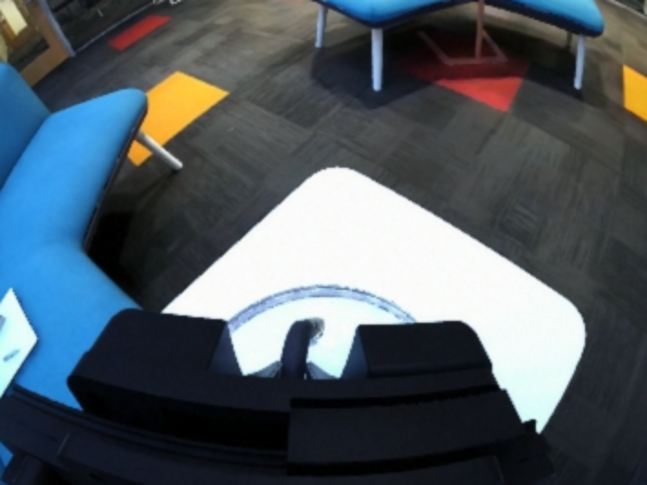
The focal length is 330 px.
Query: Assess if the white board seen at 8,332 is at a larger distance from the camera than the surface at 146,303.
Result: No.
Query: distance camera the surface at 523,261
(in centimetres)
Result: 92.8 centimetres or so.
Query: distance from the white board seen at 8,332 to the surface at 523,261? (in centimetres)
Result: About 140.1 centimetres apart.
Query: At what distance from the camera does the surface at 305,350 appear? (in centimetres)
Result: It's about 14.7 centimetres away.
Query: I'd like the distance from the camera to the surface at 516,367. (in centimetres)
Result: Roughly 25.4 centimetres from the viewpoint.
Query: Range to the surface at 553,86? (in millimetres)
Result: Around 1301 millimetres.
